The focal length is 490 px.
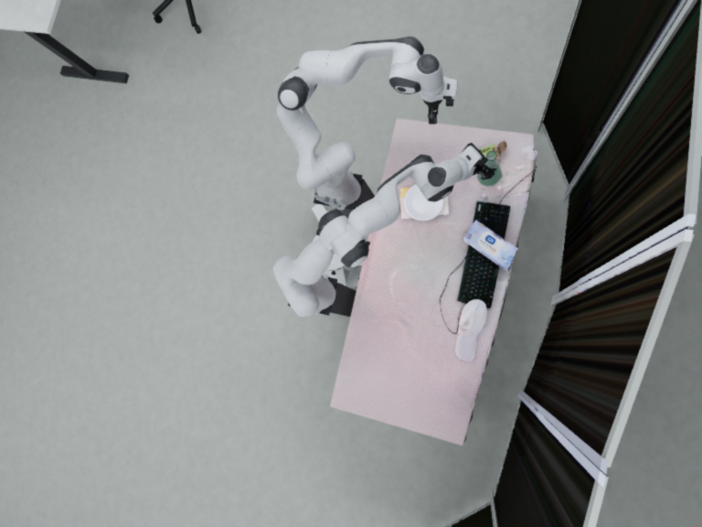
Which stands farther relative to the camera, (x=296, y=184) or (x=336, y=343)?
(x=296, y=184)

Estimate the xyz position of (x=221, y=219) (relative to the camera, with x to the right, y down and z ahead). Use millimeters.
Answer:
(-864, -296, 3263)

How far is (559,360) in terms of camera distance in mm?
1894

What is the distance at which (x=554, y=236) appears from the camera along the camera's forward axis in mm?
2744

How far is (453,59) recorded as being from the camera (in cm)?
305.4

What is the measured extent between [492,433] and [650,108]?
185.8cm

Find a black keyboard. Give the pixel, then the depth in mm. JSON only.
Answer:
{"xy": [483, 284], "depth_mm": 2065}

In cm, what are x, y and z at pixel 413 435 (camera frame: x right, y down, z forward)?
(35.3, 97.1, 275.3)

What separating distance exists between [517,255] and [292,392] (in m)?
1.551

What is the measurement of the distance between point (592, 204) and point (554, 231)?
74.8 cm

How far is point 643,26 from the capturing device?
1.441 metres

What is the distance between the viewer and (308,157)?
1.896 meters

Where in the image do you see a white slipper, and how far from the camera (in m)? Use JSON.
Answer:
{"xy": [475, 307], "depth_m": 2.049}

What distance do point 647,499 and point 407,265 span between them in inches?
67.65

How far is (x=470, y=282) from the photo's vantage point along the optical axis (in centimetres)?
208.0

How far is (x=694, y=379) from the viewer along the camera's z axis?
2476 millimetres

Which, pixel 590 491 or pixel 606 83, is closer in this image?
pixel 590 491

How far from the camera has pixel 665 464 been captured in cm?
244.6

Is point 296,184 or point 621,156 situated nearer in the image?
point 621,156
